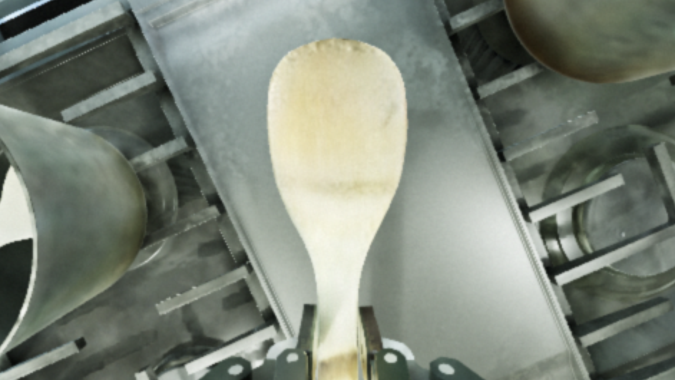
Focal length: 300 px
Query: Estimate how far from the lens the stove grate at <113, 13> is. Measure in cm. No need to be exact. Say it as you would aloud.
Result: Twenty-five centimetres.
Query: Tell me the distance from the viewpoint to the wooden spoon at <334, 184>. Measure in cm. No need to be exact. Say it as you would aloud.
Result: Fourteen centimetres.
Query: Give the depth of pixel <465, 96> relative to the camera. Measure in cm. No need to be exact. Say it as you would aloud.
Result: Twenty-six centimetres.
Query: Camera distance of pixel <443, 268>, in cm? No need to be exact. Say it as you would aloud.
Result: Twenty-seven centimetres.
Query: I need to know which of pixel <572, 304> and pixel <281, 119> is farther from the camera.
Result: Pixel <572, 304>.
